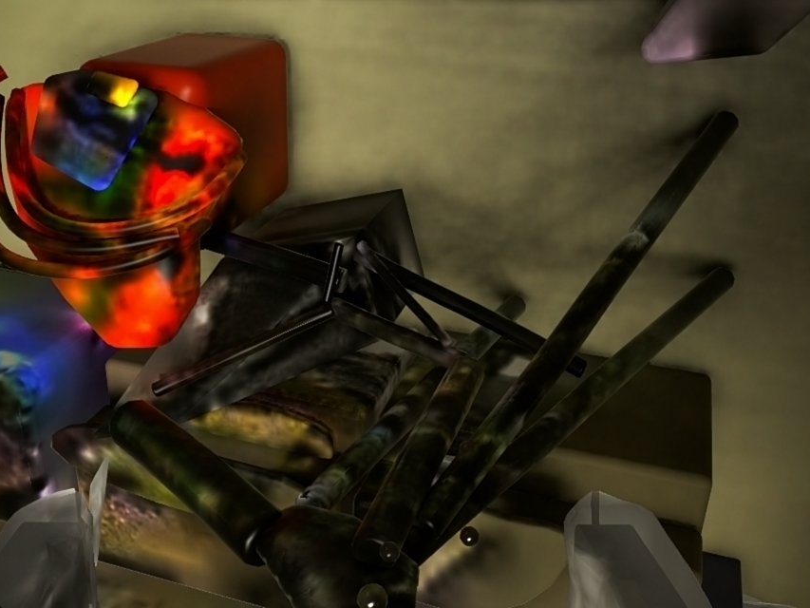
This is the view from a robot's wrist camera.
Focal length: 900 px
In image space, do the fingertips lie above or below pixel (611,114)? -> below
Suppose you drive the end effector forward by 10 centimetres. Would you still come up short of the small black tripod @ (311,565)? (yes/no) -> no
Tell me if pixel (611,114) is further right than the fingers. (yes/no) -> yes
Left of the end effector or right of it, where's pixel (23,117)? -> left
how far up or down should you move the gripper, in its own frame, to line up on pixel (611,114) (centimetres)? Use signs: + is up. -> 4.4
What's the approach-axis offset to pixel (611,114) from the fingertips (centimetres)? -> 25.2
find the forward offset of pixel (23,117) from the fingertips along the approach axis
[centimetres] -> 22.1
